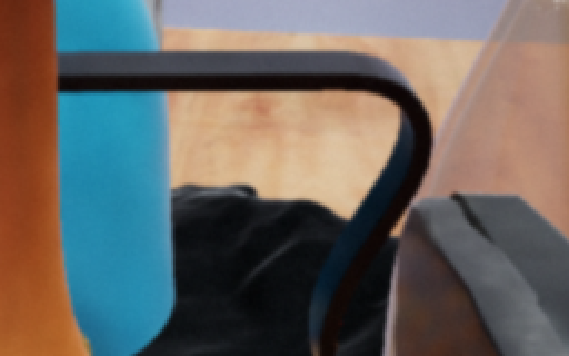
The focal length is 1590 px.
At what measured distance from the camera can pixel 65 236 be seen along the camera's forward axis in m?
0.307

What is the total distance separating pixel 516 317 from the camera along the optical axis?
0.269 ft

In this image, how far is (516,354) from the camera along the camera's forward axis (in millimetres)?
78

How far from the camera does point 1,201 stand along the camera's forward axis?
11.7cm

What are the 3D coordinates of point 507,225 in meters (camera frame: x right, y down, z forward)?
(0.013, 0.003, 0.094)

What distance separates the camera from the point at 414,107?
23.3cm

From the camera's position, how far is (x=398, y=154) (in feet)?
0.795

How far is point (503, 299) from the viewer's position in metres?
0.084

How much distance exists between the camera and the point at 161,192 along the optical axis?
32.9 centimetres

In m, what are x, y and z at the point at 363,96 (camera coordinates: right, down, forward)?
(0.037, -0.038, 0.752)

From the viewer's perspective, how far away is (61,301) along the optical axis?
0.124m

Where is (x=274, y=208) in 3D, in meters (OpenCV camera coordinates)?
(-0.004, 0.011, 0.567)
